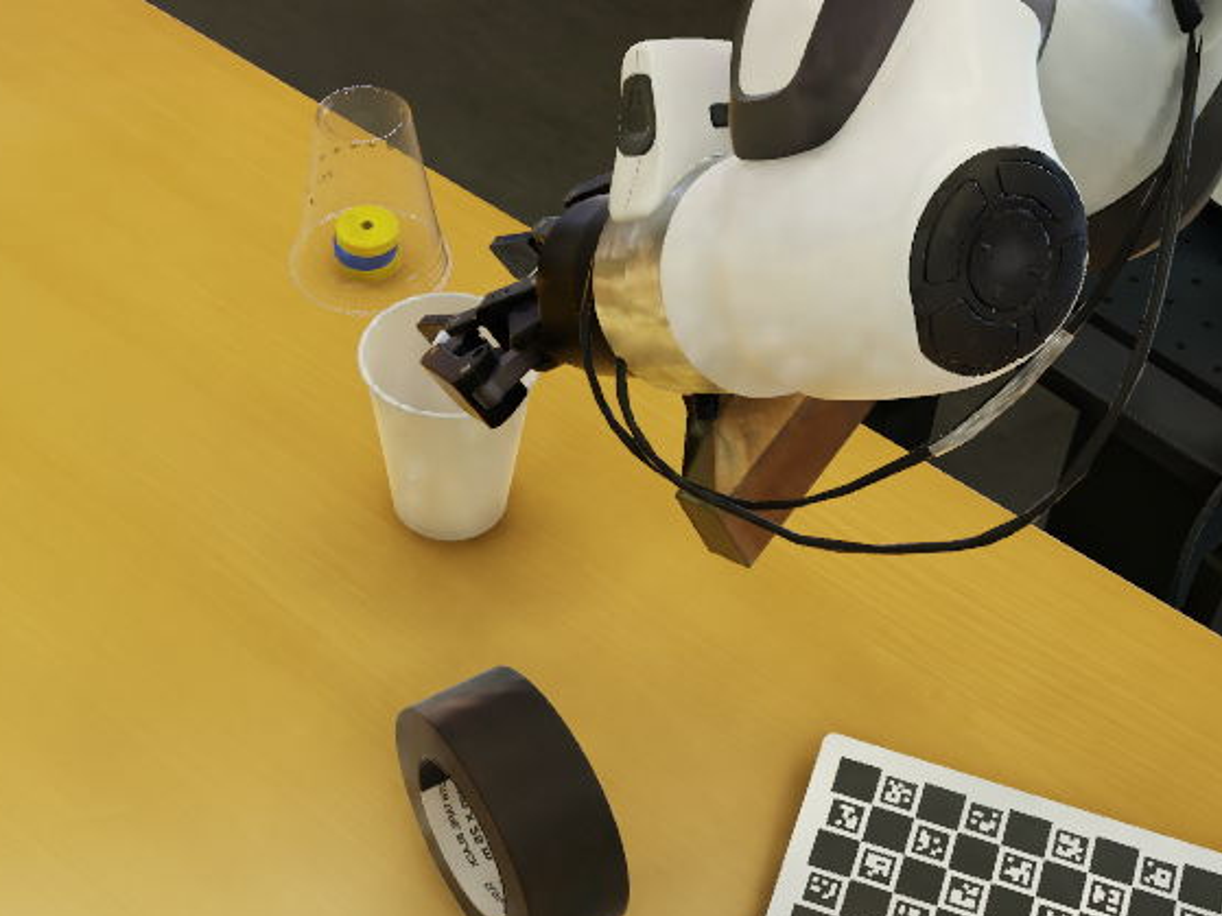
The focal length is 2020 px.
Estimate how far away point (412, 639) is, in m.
1.012
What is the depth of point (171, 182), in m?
1.234
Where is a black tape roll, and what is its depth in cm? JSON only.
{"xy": [543, 801], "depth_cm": 82.0}
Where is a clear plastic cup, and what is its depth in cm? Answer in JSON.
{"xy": [359, 171], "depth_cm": 110.2}
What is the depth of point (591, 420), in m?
1.116
